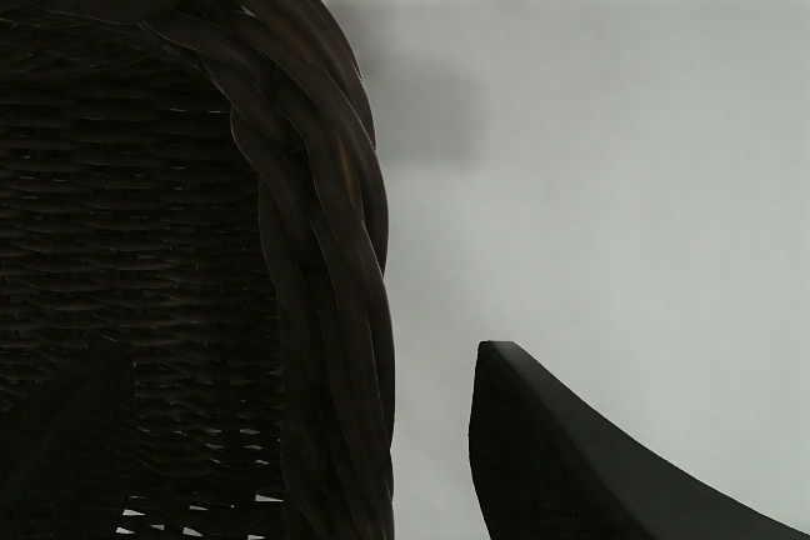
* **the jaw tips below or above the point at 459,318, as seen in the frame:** below
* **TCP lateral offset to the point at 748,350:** 11.7 cm right
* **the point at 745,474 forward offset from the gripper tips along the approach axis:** 5.9 cm
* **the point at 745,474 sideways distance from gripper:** 12.3 cm right
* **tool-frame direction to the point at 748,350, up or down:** down
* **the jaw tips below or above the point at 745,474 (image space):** above
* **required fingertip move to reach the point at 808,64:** 11.7 cm right, 3.9 cm up, 7.2 cm forward
